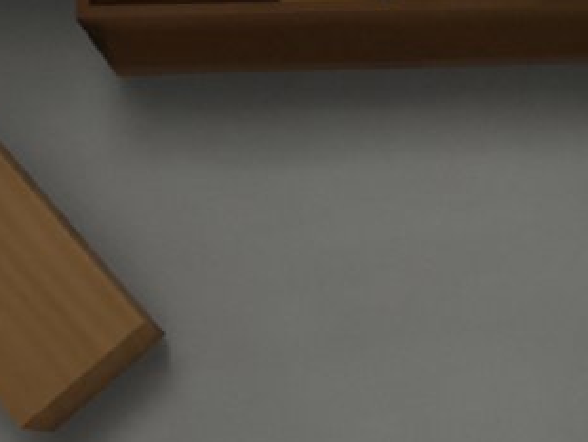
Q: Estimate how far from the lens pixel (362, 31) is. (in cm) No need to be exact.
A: 36 cm.
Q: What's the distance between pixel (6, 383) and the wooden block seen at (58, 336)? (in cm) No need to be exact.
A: 2 cm.
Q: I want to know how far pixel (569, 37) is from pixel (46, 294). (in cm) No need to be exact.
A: 20 cm.
